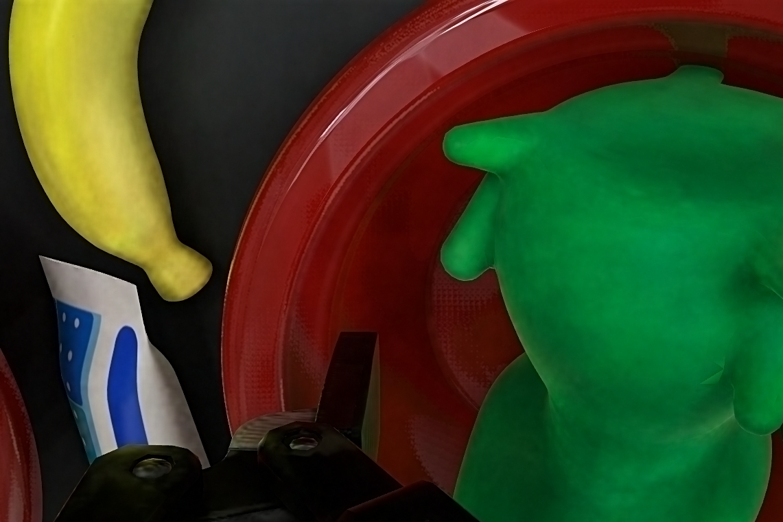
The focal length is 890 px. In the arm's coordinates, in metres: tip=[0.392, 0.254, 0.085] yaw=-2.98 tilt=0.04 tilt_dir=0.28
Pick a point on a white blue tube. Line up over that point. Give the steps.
White blue tube: at (95, 356)
Where the gripper would land: (564, 322)
Offset right in the picture ≈ -0.109 m
Offset up in the picture ≈ -0.018 m
Picture right, in the arm's axes = (cos(yaw), sin(yaw)) = (cos(-2.98), sin(-2.98)) = (-0.987, -0.161)
Picture up, in the arm's axes = (-sin(yaw), cos(yaw)) = (0.161, -0.987)
Move = offset right * picture right + offset up * picture up = -0.109 * (-0.987, -0.161) + (-0.018) * (0.161, -0.987) = (0.105, 0.035) m
New position = tip + move = (0.392, 0.254) + (0.105, 0.035) = (0.497, 0.289) m
Length of the move = sqrt(0.105^2 + 0.035^2) = 0.111 m
Already lined up (within 0.02 m)? 0.111 >= 0.02, so no
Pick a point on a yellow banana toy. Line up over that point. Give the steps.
Yellow banana toy: at (97, 137)
Where the gripper would land: (564, 322)
Offset right in the picture ≈ -0.103 m
Offset up in the picture ≈ 0.035 m
Picture right, in the arm's axes = (cos(yaw), sin(yaw)) = (cos(-2.98), sin(-2.98)) = (-0.987, -0.161)
Picture up, in the arm's axes = (-sin(yaw), cos(yaw)) = (0.161, -0.987)
Move = offset right * picture right + offset up * picture up = -0.103 * (-0.987, -0.161) + 0.035 * (0.161, -0.987) = (0.107, -0.018) m
New position = tip + move = (0.392, 0.254) + (0.107, -0.018) = (0.499, 0.236) m
Length of the move = sqrt(0.107^2 + (-0.018)^2) = 0.109 m
Already lined up (within 0.02 m)? 0.109 >= 0.02, so no
